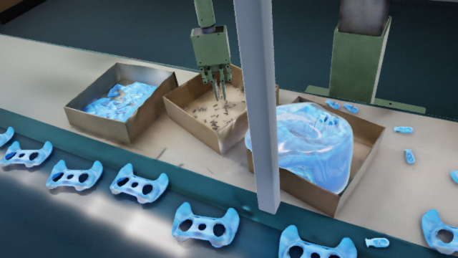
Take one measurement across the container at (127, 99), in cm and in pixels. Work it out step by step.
Real span ≈ 29.7 cm
Opposite edges: (90, 131), (163, 69)
Apparent span = √((163 - 90)² + (131 - 69)²) = 96 px
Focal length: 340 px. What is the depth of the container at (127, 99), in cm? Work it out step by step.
Distance from the camera = focal length · real span / apparent span = 340 · 29.7 / 96 = 105.2 cm
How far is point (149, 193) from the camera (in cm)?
82.4
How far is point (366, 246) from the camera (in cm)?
68.4
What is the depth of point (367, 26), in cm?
99.0
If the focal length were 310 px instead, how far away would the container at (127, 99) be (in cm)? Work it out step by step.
Distance from the camera = focal length · real span / apparent span = 310 · 29.7 / 96 = 95.9 cm
